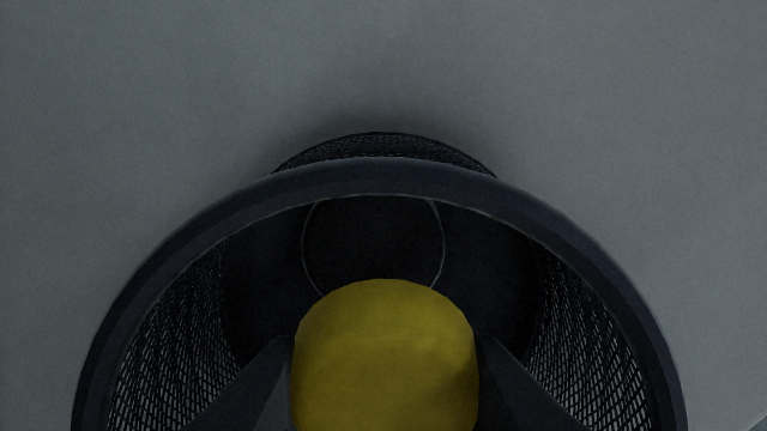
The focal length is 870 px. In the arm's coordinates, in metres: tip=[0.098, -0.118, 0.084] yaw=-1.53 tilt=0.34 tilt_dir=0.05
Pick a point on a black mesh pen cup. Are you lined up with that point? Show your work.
Black mesh pen cup: at (506, 267)
Going straight down, the gripper lands at: (384, 266)
Error right in the image ≈ 0.031 m
Error up in the image ≈ -0.005 m
Image right, in the arm's axes = (cos(yaw), sin(yaw)) = (cos(-1.53), sin(-1.53)) = (0.041, -0.999)
Image up, in the arm's axes = (-sin(yaw), cos(yaw)) = (0.999, 0.041)
Move = error right × image right + error up × image up = 0.031 × (0.041, -0.999) + (-0.005) × (0.999, 0.041) = (-0.004, -0.031) m
Goal = tip + move = (0.098, -0.118) + (-0.004, -0.031) = (0.094, -0.149) m
Length of the move = √((-0.004)² + (-0.031)²) = 0.031 m
Lined up (within 0.02 m)? 0.031 ≥ 0.02, so no
